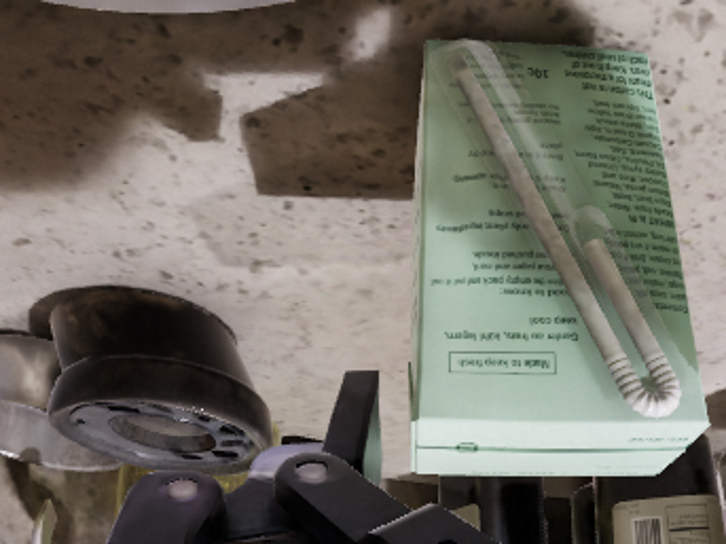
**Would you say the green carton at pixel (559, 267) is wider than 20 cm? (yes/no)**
no

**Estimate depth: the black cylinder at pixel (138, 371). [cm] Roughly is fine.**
~28 cm

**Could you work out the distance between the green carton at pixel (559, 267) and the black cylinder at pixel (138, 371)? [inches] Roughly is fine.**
~7 in

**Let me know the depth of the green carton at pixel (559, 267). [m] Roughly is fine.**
~0.17 m

